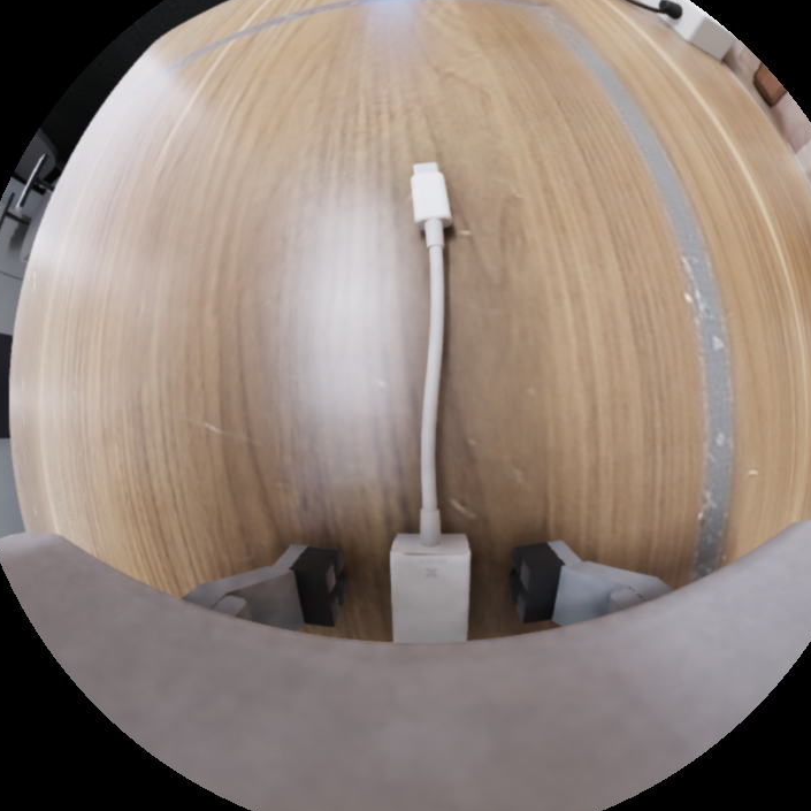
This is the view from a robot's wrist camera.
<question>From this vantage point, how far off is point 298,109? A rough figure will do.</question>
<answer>Measured from the camera, point 298,109 is 10 cm away.</answer>
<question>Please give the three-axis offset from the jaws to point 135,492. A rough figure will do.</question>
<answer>In the end effector's own frame, reaching point 135,492 takes a move of 12 cm left, 1 cm up and 1 cm forward.</answer>
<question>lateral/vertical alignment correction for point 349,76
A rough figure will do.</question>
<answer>For a straight-on approach to point 349,76, shift the end effector 4 cm left and 20 cm up.</answer>
